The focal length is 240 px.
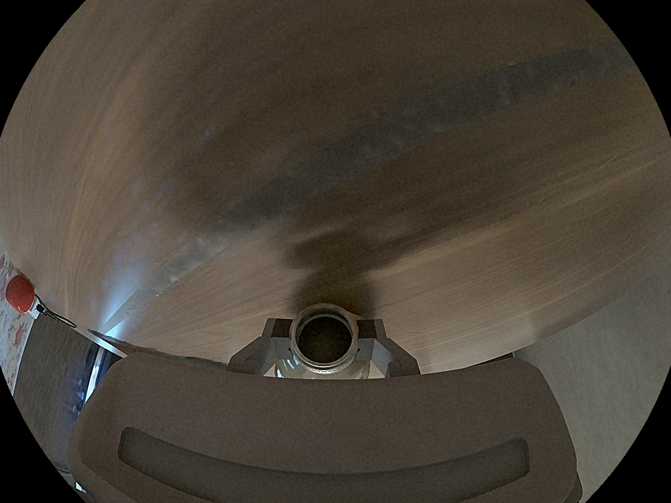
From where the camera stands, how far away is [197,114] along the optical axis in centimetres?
7.6

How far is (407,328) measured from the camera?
22.2cm

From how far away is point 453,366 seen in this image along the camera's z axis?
37.2 cm

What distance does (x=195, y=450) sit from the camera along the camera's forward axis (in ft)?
0.166

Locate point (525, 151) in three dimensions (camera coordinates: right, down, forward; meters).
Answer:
(0.090, -0.047, 0.084)

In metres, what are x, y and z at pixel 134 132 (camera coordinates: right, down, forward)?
(-0.093, -0.055, 0.076)

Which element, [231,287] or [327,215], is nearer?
[327,215]

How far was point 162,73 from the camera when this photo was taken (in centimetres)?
6.0

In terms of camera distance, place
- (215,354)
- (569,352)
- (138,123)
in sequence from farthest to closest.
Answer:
(569,352)
(215,354)
(138,123)

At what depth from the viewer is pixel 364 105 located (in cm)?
7.8

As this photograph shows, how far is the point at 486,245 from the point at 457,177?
60 millimetres

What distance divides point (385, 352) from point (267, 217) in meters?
0.088

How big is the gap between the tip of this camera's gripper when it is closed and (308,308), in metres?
0.022

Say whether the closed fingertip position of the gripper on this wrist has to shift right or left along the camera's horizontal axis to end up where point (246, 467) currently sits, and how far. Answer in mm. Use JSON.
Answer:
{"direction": "left", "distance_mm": 21}

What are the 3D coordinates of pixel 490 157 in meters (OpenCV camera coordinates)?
(0.070, -0.043, 0.090)

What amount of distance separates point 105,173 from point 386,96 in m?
0.148

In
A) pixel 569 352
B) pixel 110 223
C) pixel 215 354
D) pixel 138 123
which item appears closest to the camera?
pixel 138 123

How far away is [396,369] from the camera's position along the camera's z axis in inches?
3.74

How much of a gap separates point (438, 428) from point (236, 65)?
142 mm

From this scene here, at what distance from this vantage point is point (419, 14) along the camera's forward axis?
0.050m

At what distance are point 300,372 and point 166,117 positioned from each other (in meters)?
0.154

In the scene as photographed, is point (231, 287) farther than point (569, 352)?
No

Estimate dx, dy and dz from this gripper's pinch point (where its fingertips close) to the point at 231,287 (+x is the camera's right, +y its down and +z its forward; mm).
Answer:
(-71, -16, 32)

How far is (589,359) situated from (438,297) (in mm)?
1164

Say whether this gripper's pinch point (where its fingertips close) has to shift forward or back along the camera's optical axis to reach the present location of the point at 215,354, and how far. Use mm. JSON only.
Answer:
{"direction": "forward", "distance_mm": 175}

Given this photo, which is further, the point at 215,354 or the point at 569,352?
the point at 569,352

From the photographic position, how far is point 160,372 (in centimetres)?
7.5
